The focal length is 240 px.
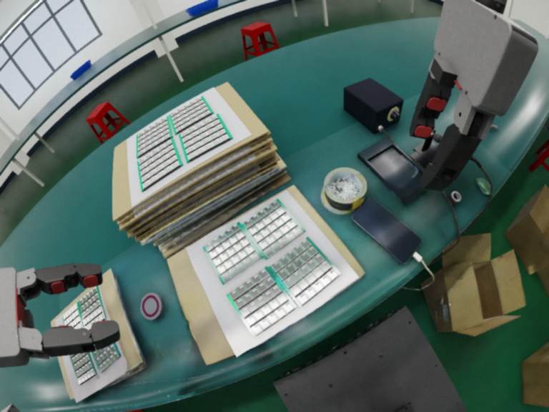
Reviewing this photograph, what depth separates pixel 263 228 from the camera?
0.515m

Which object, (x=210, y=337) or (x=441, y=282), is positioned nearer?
(x=210, y=337)

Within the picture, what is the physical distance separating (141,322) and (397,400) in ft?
2.621

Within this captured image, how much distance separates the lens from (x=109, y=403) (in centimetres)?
35.3

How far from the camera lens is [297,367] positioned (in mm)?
753

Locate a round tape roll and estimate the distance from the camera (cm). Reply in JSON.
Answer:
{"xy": [348, 178], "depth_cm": 53.7}

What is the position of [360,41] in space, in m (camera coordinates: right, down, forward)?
(0.423, -0.809, 0.921)

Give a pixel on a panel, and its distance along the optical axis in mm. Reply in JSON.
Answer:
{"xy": [209, 133], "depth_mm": 467}

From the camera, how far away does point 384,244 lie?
442 millimetres

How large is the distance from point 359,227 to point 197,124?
421 millimetres

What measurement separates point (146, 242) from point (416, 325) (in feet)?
2.767

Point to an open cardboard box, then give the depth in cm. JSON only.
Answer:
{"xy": [474, 294], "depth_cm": 73.5}

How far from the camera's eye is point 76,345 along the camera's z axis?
0.231m

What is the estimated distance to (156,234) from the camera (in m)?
0.500

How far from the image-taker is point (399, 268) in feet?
1.381

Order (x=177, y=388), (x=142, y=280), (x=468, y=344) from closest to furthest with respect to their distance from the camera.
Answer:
(x=177, y=388) < (x=142, y=280) < (x=468, y=344)

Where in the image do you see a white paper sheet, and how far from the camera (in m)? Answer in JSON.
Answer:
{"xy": [215, 297], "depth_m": 0.459}

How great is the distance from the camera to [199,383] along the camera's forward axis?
0.374 meters

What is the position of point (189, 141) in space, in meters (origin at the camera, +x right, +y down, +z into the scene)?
(-0.180, -0.137, 0.471)

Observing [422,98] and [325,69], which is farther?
[325,69]

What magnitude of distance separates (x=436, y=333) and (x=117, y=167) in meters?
1.474
